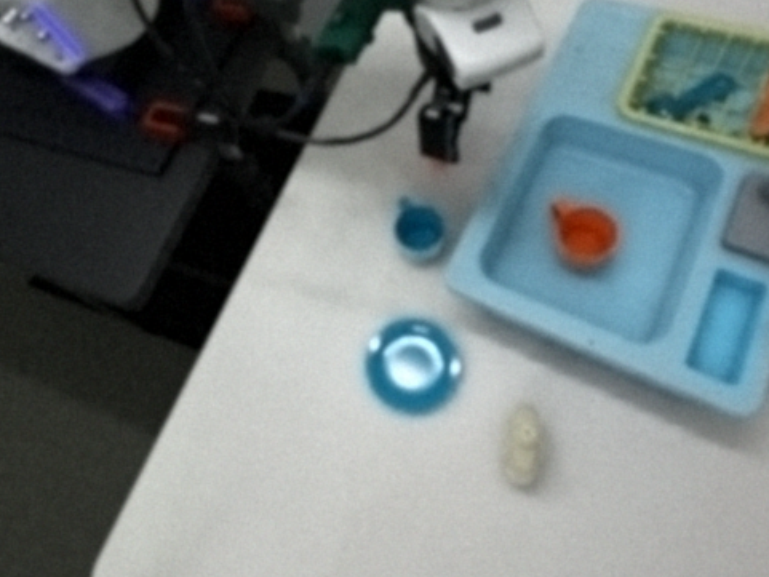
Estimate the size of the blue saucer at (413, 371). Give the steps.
Actual size ~ 9.7 cm
Edges: (411, 318), (411, 412)
Apparent size = 412 - 318 = 94 px
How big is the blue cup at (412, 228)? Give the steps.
Actual size ~ 5.7 cm
Edges: (395, 220), (441, 241)
Apparent size = sqrt((441 - 395)**2 + (241 - 220)**2) = 51 px
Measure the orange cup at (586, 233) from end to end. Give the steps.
Actual size ~ 5.9 cm
Edges: (581, 206), (594, 265)
Apparent size = sqrt((594 - 581)**2 + (265 - 206)**2) = 60 px
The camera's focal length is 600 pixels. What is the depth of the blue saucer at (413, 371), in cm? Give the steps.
Depth = focal length * actual size / apparent size = 600 * 9.7 / 94 = 61.9 cm
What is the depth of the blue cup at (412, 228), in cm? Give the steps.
Depth = focal length * actual size / apparent size = 600 * 5.7 / 51 = 67.1 cm
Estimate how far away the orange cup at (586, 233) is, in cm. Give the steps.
Depth = focal length * actual size / apparent size = 600 * 5.9 / 60 = 59.0 cm
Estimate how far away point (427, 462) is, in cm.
58.8
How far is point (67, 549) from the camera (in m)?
1.25
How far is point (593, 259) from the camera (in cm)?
56.8
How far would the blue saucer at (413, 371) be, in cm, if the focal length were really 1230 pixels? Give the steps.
Depth = focal length * actual size / apparent size = 1230 * 9.7 / 94 = 126.9 cm
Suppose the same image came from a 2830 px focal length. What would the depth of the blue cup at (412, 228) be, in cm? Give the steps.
Depth = focal length * actual size / apparent size = 2830 * 5.7 / 51 = 316.3 cm
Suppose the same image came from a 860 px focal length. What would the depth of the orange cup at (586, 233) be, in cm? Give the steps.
Depth = focal length * actual size / apparent size = 860 * 5.9 / 60 = 84.6 cm
